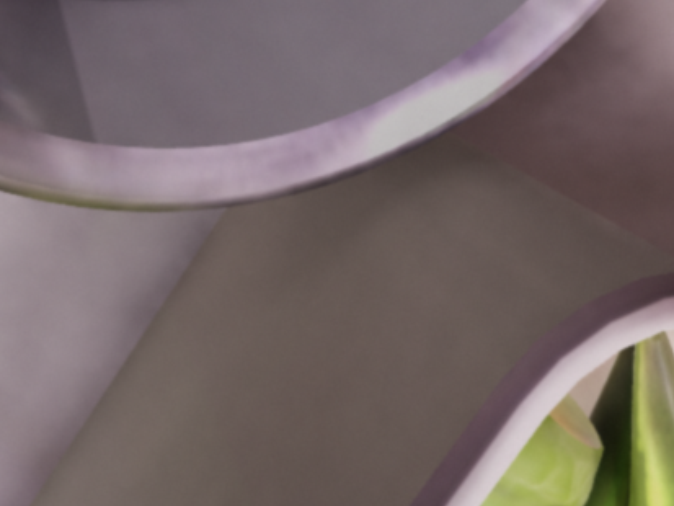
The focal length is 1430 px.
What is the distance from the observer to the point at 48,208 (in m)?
0.31

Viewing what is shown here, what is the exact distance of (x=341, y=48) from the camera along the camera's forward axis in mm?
258

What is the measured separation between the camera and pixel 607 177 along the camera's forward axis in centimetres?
35.7

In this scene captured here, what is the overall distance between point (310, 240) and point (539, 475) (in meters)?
0.09

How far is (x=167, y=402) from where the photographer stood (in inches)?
11.64

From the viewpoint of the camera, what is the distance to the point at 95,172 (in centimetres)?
23.1

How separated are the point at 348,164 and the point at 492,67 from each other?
0.03 m

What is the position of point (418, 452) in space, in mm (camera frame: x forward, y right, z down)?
(212, 12, 29)

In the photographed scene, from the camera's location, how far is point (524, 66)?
0.819 ft

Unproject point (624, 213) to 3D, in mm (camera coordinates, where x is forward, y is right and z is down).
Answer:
(363, 71, -10)

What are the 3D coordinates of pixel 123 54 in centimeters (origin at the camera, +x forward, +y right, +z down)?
(25.7, -3.9, -3.6)

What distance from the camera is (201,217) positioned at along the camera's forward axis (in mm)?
323

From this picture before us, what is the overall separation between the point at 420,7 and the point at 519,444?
0.10m

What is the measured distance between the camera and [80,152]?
9.03 inches

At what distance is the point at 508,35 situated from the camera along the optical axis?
9.79 inches
